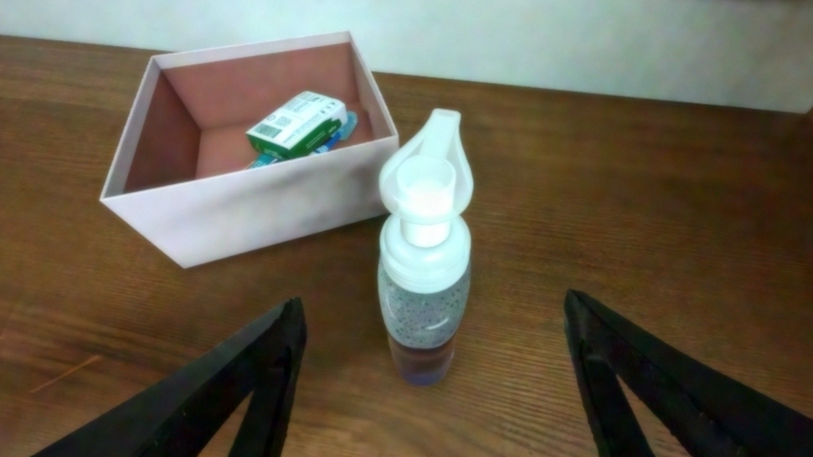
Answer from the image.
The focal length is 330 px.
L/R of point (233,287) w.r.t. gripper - Left.
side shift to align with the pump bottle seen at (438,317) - Right: 0.3cm.
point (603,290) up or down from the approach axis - Down.
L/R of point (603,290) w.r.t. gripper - Right.
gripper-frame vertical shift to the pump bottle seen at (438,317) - Down: 4.1cm.
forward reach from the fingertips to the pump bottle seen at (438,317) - 4.2cm.
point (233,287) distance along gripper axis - 14.3cm.
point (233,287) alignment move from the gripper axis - Left: 15.5cm, down: 10.5cm.
